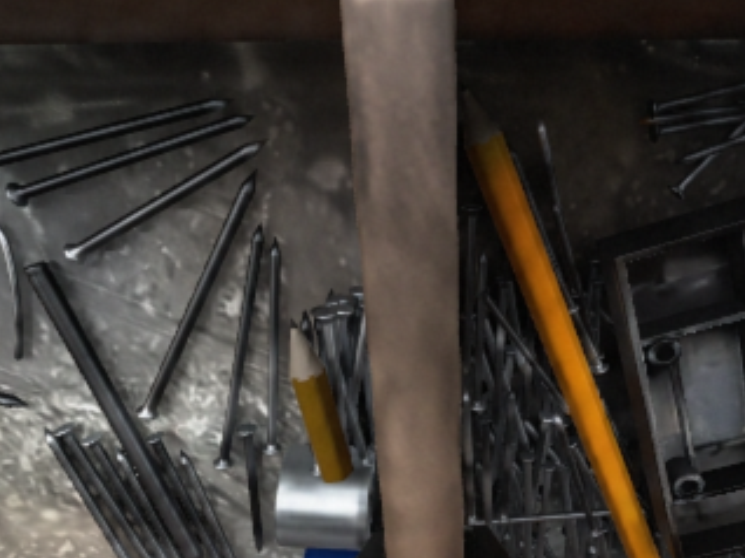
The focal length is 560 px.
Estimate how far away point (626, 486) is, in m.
0.13
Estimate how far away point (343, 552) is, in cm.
13.8
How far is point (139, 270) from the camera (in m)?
0.12
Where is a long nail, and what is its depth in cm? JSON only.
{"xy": [172, 195], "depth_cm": 11.0}
